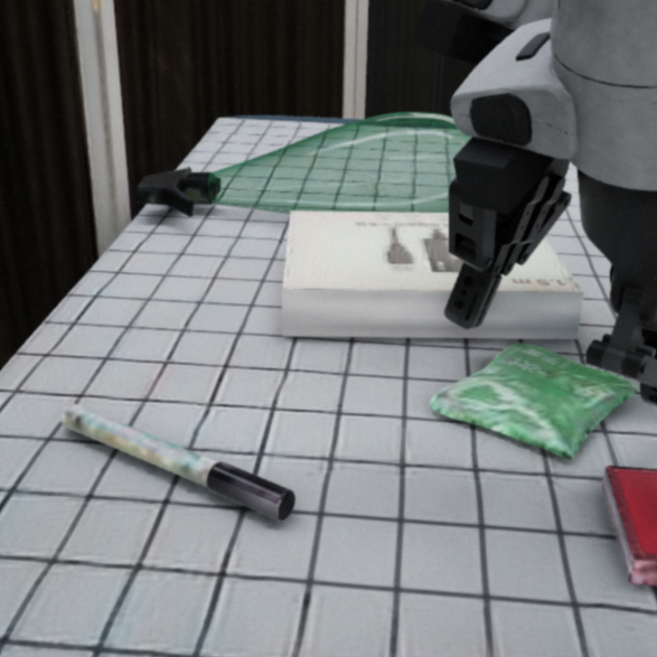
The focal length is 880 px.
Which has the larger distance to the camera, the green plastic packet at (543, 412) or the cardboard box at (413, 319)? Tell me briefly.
Probably the cardboard box.
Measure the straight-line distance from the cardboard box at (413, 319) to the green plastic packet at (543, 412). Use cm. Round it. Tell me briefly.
Somewhere around 13 cm.
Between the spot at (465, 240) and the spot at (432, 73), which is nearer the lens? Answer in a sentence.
The closer one is the spot at (465, 240).
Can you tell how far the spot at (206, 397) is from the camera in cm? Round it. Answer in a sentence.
Its depth is about 53 cm.
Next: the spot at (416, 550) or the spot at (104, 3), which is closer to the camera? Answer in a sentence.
It looks like the spot at (416, 550) is nearer.
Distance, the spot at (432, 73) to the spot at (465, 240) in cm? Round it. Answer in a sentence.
I'd say 119 cm.
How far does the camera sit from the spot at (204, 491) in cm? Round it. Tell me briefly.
About 44 cm from the camera.
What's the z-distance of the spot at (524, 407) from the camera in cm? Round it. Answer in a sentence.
It's 50 cm away.
